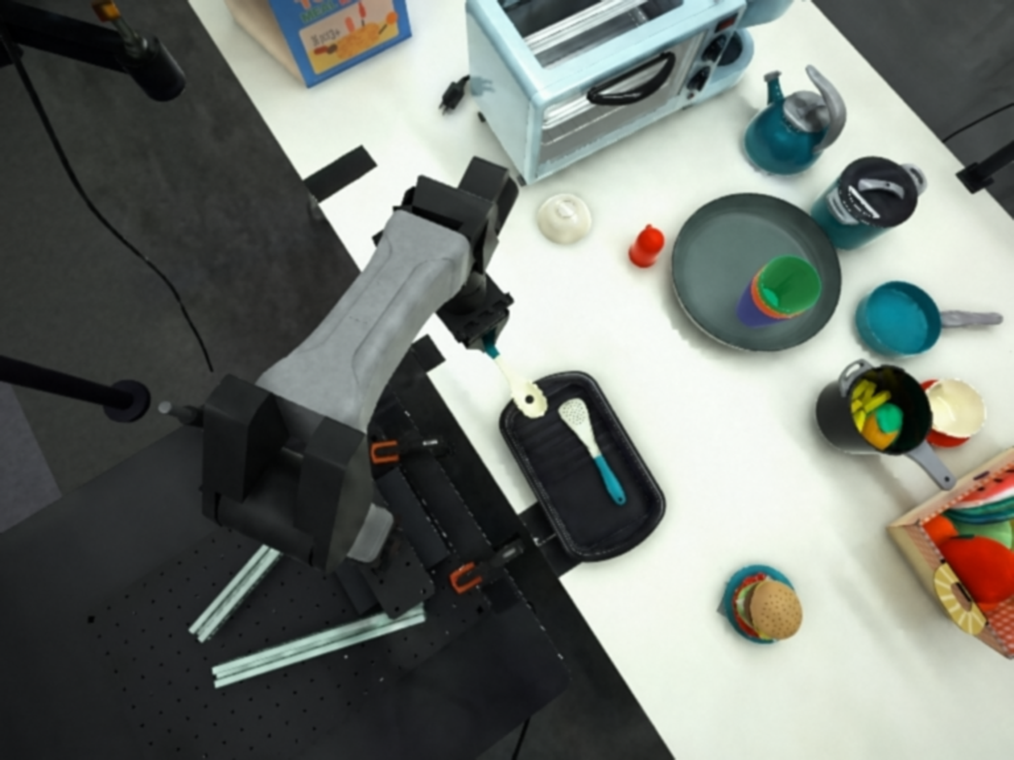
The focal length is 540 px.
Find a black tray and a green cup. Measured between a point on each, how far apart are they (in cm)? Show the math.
Black tray: at (548, 442), depth ≈ 76.5 cm
Green cup: at (791, 289), depth ≈ 75.2 cm
Offset across the image ≈ 40.0 cm
Depth offset = 76.5 - 75.2 = 1.3 cm
Total distance = √(offset across the image² + depth offset²) = √(40.0² + 1.3²) = 40.0 cm
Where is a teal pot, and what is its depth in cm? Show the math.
Pixel: (833, 223)
Edge pixels: (822, 192), (869, 242)
Size in the image = √((869 - 822)² + (242 - 192)²) = 69 px
Real size ≈ 10.2 cm
Depth = focal length × real size / size in the image = 540 × 10.2 / 69 = 79.8 cm
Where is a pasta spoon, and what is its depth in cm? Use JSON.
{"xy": [519, 393], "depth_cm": 68.5}
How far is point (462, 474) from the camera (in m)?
1.522
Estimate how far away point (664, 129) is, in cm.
87.9
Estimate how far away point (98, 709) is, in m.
0.702
